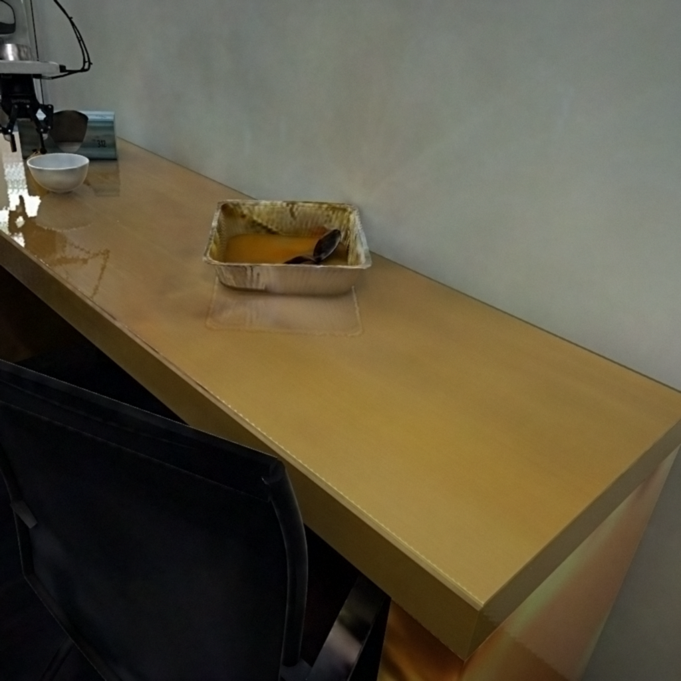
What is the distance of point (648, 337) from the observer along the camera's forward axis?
101.7 cm

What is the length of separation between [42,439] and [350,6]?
0.935m

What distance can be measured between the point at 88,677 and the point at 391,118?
126.0 cm

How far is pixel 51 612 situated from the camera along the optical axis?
38.08 inches

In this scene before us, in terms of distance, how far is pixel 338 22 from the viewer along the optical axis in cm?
126.6

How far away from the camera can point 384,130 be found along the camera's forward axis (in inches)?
49.72

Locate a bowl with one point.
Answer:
[67, 165]

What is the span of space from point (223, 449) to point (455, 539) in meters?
0.276

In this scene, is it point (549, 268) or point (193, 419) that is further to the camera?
point (549, 268)

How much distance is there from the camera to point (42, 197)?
1.466 metres

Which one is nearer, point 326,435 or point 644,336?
point 326,435

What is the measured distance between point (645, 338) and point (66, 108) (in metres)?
1.931

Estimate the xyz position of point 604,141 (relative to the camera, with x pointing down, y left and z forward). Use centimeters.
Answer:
(-28.9, -38.2, 97.6)

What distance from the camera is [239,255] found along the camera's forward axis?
1.271 metres

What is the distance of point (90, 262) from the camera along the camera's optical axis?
1.202 metres

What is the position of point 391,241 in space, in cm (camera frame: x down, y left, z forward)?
(-19.7, -10.1, 133.5)

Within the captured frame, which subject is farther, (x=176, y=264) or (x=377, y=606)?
(x=176, y=264)

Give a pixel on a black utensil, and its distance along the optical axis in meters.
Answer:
(330, 241), 1.315 meters

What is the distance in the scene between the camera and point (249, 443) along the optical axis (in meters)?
0.841
